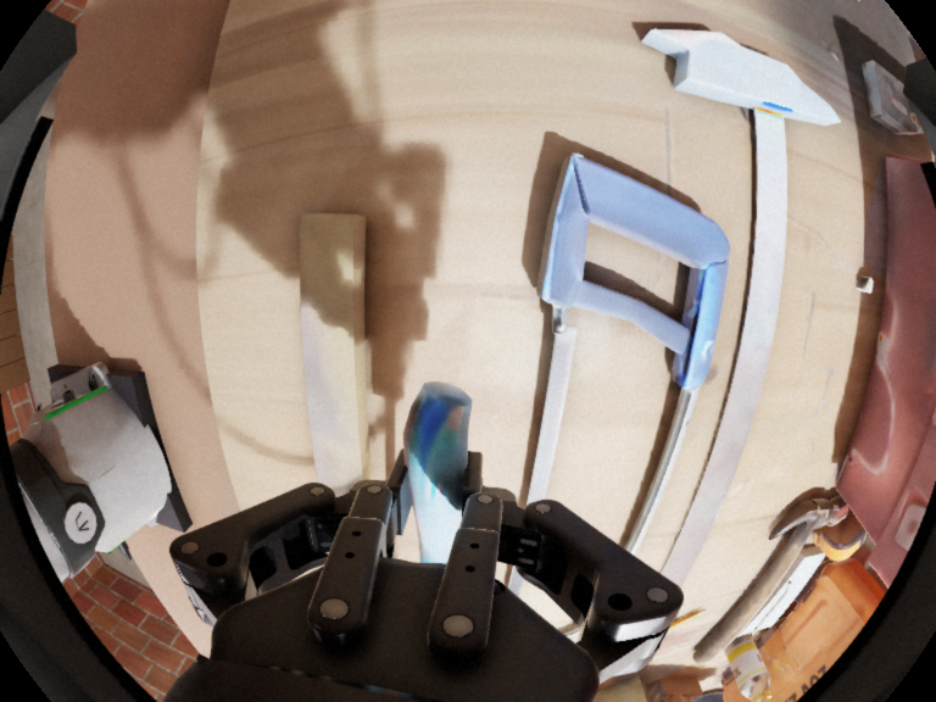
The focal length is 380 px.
approach-axis distance from fingertips to the hacksaw @ (620,199): 3.2 cm
in-plane offset from the gripper's centerline to the hacksaw @ (620,199): 9.0 cm right and 12.8 cm up
L/R of the long tan bar @ (326,272) w.r.t. gripper: Left
